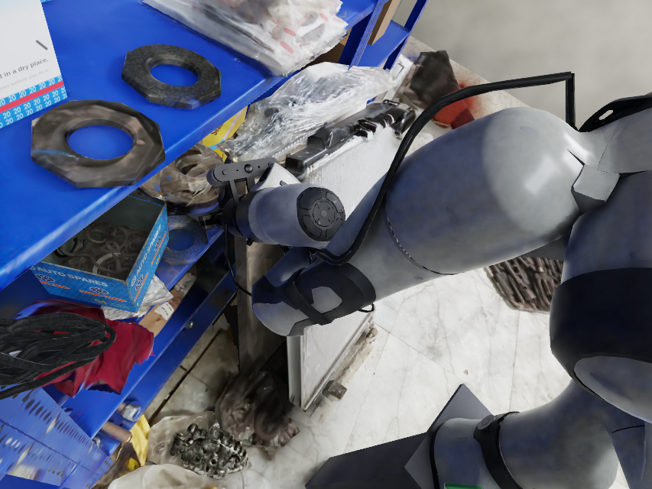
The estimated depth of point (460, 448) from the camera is 61 cm.
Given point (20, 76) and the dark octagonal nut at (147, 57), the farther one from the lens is the dark octagonal nut at (147, 57).
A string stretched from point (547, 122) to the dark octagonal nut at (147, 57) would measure 44 cm.
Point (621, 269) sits 18 cm from the camera.
